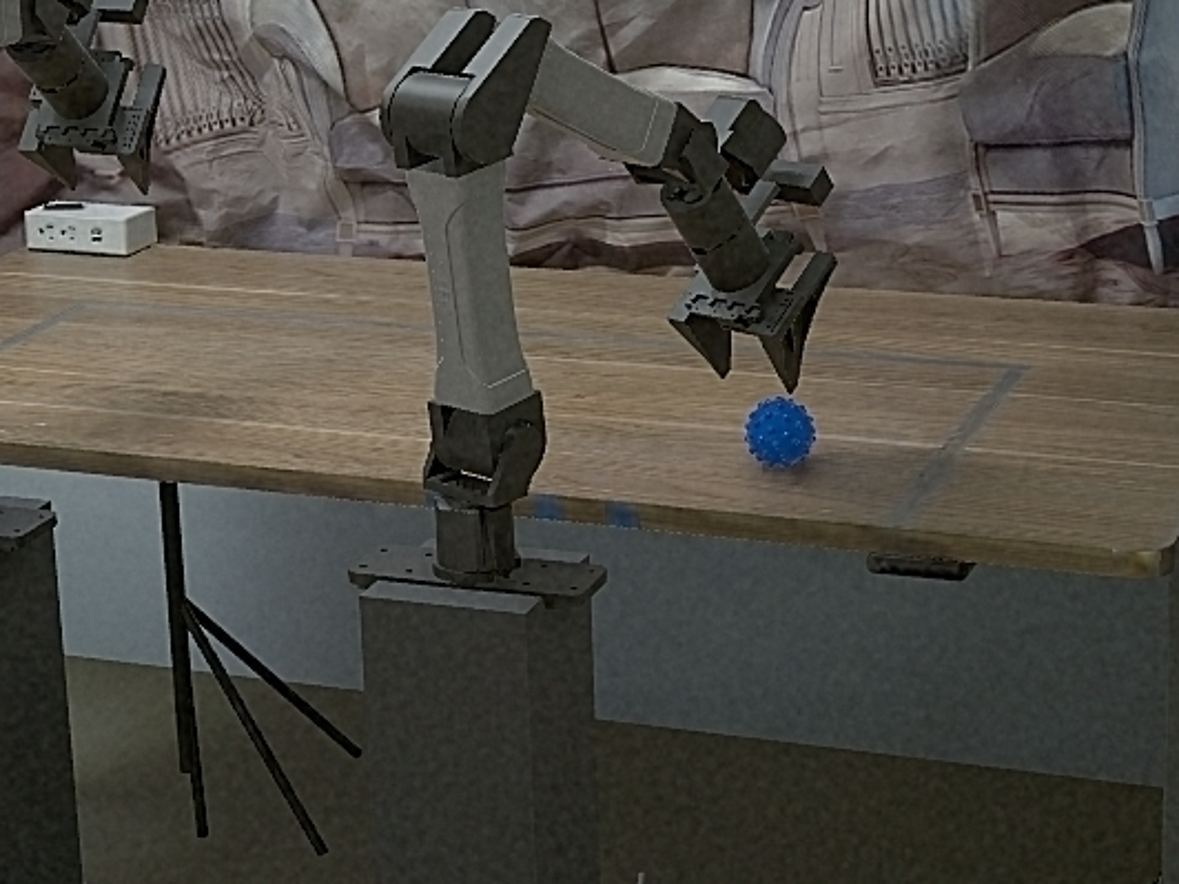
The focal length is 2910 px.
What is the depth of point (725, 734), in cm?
415.5
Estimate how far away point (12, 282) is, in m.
3.314
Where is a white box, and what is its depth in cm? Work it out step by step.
Position in the image: (118, 238)
Edges: (24, 224), (157, 234)
Size in pixels = √((157 - 24)² + (234 - 224)²) = 133 px
Physical size ≈ 15.7 cm
Distance from the camera = focal length · physical size / size in pixels = 2910 · 15.7 / 133 = 343.5 cm
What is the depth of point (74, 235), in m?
3.424
